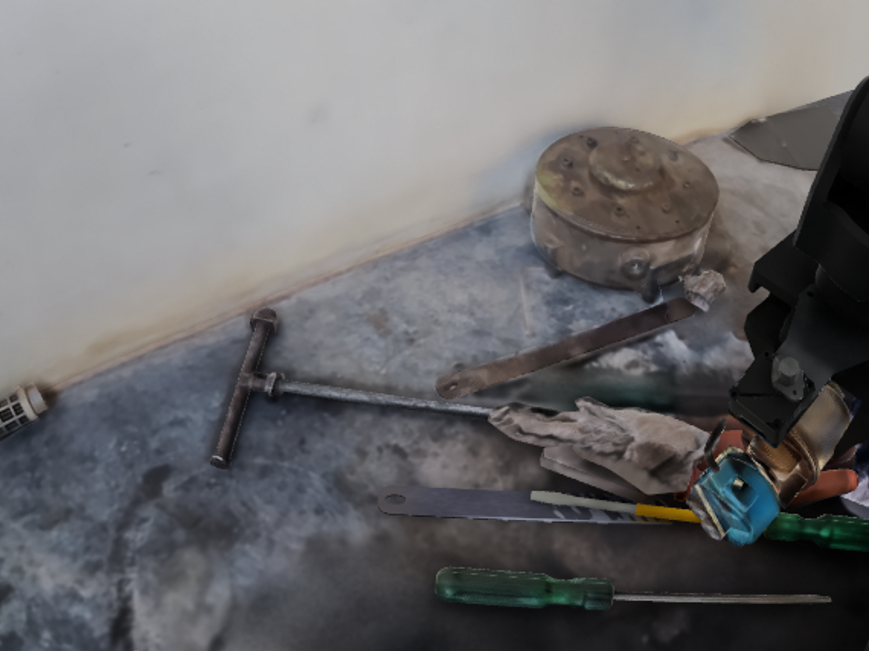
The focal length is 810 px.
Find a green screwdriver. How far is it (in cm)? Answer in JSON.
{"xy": [827, 529], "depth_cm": 46.8}
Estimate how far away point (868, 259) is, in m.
0.298
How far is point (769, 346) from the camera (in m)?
0.369
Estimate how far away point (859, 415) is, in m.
0.345
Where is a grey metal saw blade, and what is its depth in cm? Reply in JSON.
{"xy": [474, 499], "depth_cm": 50.0}
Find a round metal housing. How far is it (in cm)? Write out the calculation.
Position in the image: (645, 232)
Opposite edges: (535, 178), (705, 240)
Span in the image = √((705 − 535)² + (240 − 178)²) = 181 px
Real span ≈ 14.6 cm
Distance = focal length × real span / span in the image = 810 × 14.6 / 181 = 65.3 cm
